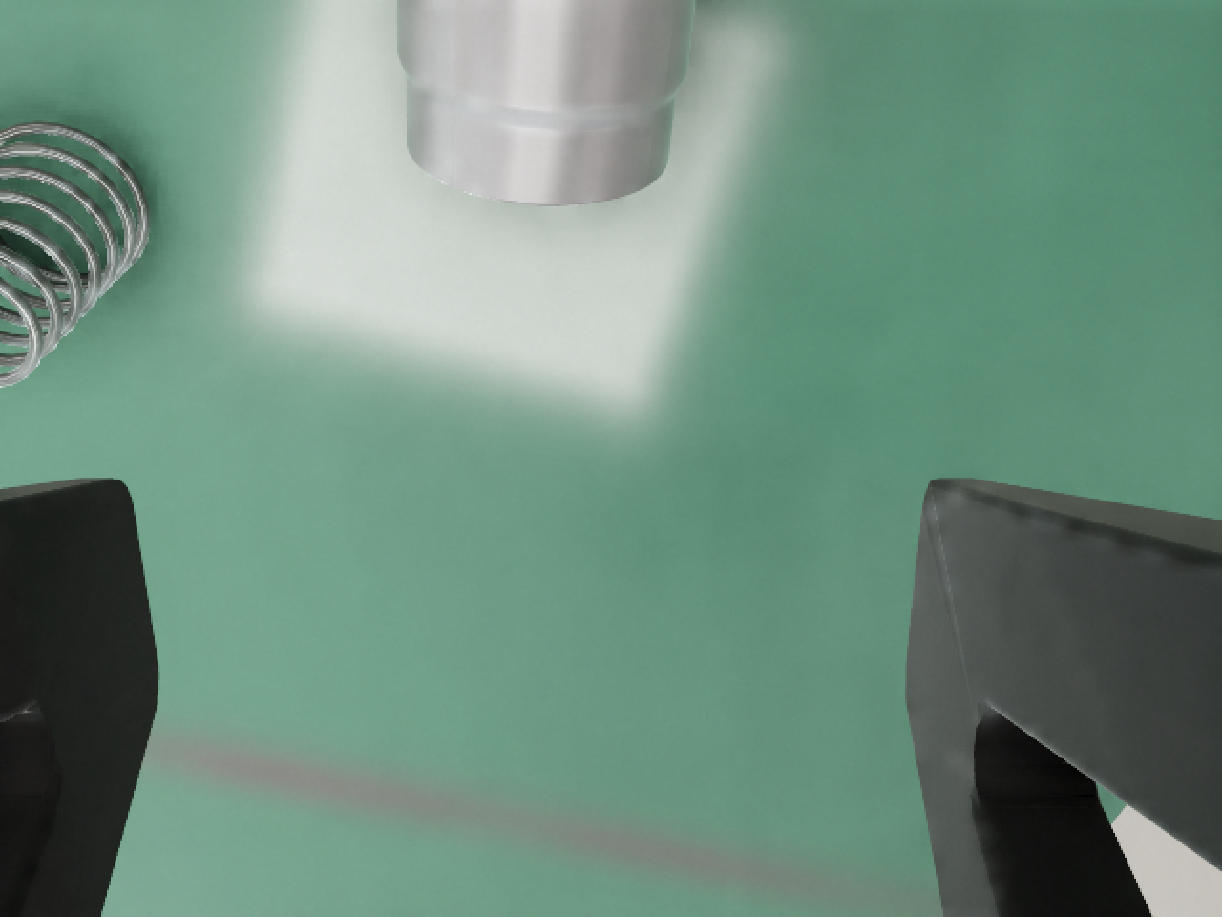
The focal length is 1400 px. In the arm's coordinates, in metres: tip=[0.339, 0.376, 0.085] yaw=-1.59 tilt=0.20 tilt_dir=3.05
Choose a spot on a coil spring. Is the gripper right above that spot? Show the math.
Coil spring: at (29, 319)
Going straight down, the gripper lands at: (565, 205)
Offset right in the picture ≈ -0.048 m
Offset up in the picture ≈ -0.010 m
Picture right, in the arm's axes = (cos(yaw), sin(yaw)) = (cos(-1.59), sin(-1.59)) = (-0.019, -1.000)
Picture up, in the arm's axes = (-sin(yaw), cos(yaw)) = (1.000, -0.019)
Move = offset right · picture right + offset up · picture up = -0.048 · (-0.019, -1.000) + (-0.010) · (1.000, -0.019) = (-0.009, 0.048) m
New position = tip + move = (0.339, 0.376) + (-0.009, 0.048) = (0.330, 0.424) m
Length of the move = √((-0.009)² + 0.048²) = 0.049 m
Lined up (within 0.02 m)? 0.049 ≥ 0.02, so no
